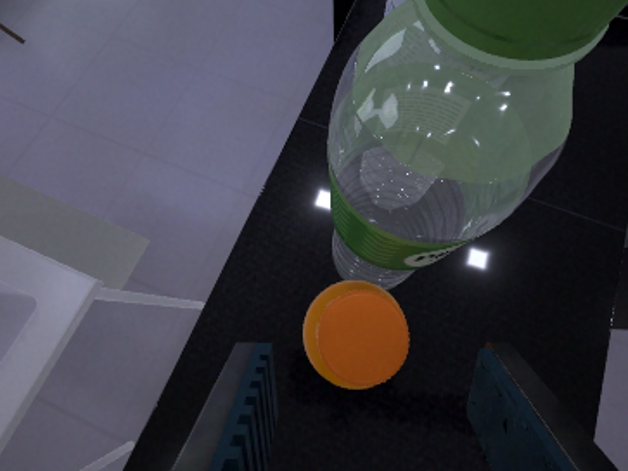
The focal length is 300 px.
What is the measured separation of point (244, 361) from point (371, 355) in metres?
0.038

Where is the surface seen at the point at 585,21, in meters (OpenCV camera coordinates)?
(0.036, -0.028, 0.038)

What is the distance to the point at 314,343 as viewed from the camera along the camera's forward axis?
11.8 centimetres

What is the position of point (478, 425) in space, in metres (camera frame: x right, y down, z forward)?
(0.041, 0.047, 0.071)

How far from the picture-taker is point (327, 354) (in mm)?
90

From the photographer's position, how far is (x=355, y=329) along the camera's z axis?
9.1cm

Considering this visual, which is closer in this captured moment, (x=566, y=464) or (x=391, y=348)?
(x=566, y=464)

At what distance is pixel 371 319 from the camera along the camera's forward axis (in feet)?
0.301

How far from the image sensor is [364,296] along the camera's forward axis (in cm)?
9.4

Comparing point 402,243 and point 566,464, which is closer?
point 566,464

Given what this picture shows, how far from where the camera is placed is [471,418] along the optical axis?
2.94 inches

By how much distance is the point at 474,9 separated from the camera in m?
0.041

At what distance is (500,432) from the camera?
0.200ft

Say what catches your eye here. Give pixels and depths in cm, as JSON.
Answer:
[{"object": "tall water bottle", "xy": [464, 137], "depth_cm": 5.7}]

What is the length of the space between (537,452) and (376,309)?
4.9 centimetres

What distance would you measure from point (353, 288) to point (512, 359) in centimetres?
6.4

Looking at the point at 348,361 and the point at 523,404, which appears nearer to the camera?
the point at 523,404

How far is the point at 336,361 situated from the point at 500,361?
0.143 feet
